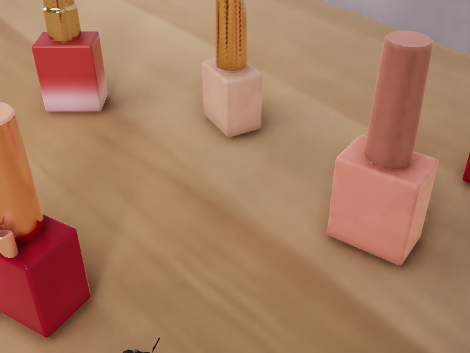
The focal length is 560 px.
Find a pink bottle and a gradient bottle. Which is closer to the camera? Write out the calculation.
Pink bottle: at (359, 192), depth ≈ 20.7 cm
Gradient bottle: at (62, 86), depth ≈ 30.5 cm
Comparison: 20.7 < 30.5
Closer to the camera: pink bottle
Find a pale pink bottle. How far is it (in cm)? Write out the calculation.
Location: (237, 116)
Opposite edges: (232, 70), (232, 136)
Size in the image = 136 - 70 = 66 px
Real size ≈ 3.4 cm
Depth = focal length × real size / size in the image = 560 × 3.4 / 66 = 28.8 cm
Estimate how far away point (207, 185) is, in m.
0.257
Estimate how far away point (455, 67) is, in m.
0.362
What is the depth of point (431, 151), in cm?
28.1
